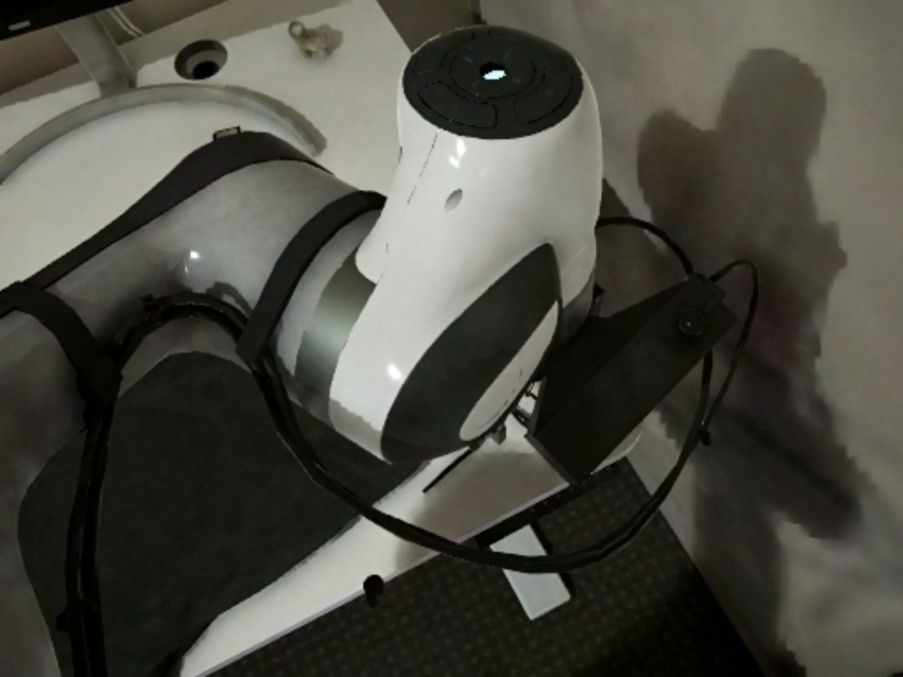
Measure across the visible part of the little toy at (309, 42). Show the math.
Real size ~ 4.5 cm
Opposite edges: (289, 35), (327, 49)
Apparent size = sqrt((327 - 289)**2 + (49 - 35)**2) = 40 px
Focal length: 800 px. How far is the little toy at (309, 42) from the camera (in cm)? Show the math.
Distance = focal length * real size / apparent size = 800 * 4.5 / 40 = 90.0 cm
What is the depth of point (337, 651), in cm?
152.1
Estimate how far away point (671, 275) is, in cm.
101.7
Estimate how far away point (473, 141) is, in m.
0.29
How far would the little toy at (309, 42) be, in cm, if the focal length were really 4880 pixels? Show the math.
Distance = focal length * real size / apparent size = 4880 * 4.5 / 40 = 549.0 cm
